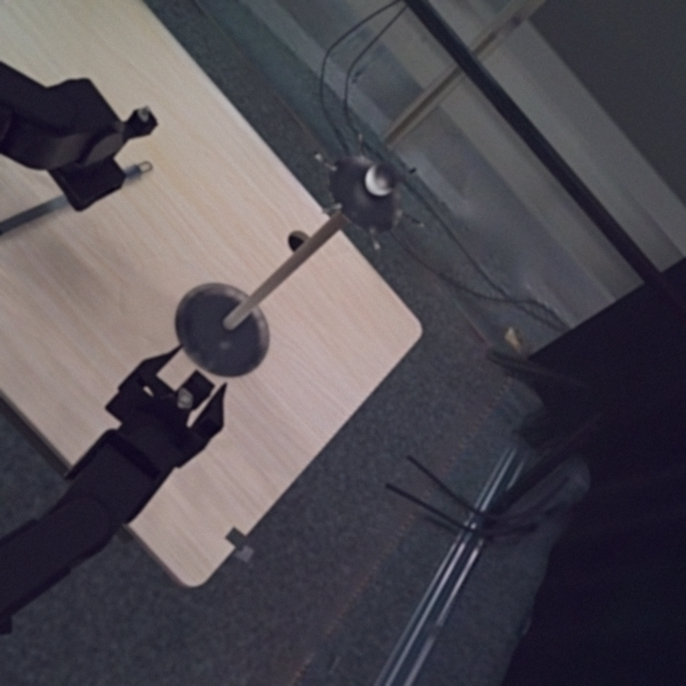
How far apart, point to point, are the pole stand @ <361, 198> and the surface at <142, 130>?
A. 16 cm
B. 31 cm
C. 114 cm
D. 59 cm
B

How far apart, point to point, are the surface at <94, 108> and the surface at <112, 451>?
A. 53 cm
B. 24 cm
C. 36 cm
C

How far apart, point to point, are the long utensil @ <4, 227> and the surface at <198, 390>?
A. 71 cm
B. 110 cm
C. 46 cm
C

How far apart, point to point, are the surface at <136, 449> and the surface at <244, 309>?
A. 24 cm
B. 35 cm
B

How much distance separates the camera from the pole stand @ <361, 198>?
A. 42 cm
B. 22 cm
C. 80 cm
C

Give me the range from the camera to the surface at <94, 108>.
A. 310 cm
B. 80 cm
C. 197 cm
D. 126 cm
B

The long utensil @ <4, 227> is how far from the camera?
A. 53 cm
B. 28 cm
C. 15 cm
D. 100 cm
D

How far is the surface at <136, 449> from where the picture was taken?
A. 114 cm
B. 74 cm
B

